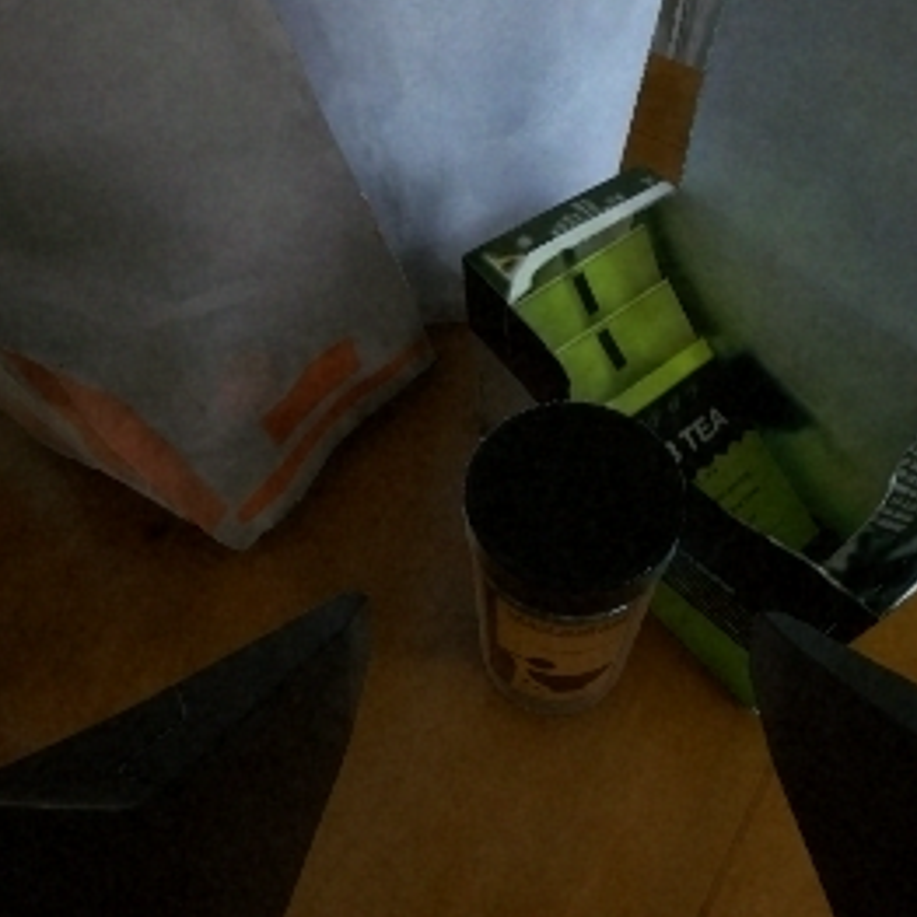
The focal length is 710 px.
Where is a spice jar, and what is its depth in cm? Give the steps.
Location: (551, 680)
Edge pixels: (480, 631), (629, 651)
Size in pixels = sqrt((629 - 480)^2 + (651 - 631)^2) = 150 px
Real size: about 3.6 cm
Depth = focal length * real size / size in pixels = 710 * 3.6 / 150 = 17.0 cm
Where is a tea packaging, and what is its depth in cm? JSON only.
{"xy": [631, 260], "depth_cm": 22.8}
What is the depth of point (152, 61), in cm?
14.1
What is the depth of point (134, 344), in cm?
17.2
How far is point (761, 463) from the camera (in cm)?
23.3
